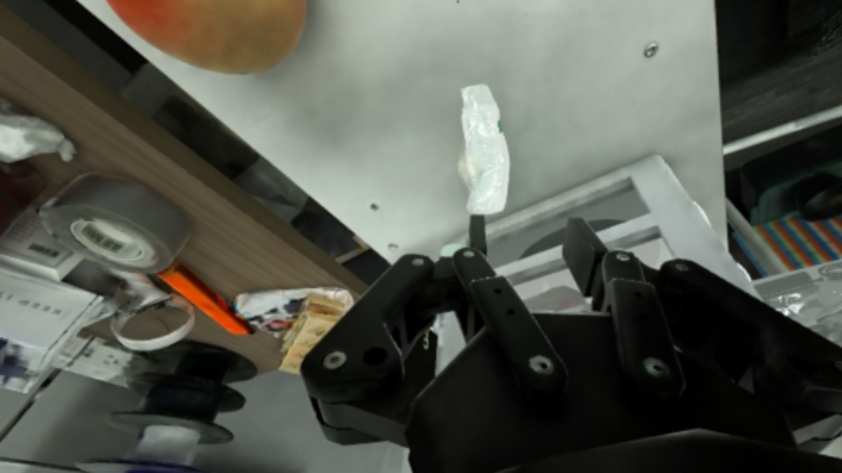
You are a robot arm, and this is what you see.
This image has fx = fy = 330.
The grey duct tape roll located at <127, 228> right of the gripper? Reply YES or NO. NO
Determine if the end effector, advanced 22 centimetres along its pointing direction, would still be short of the grey duct tape roll located at <127, 228>. Reply YES or NO. NO
right of the claw: the point at <539, 202>? Reply YES or NO. YES
Could you tell me how far to the left or right the point at <583, 307> is from the fingers? right: 4.4 centimetres
To center the gripper on the point at <421, 62>, go left or right? left
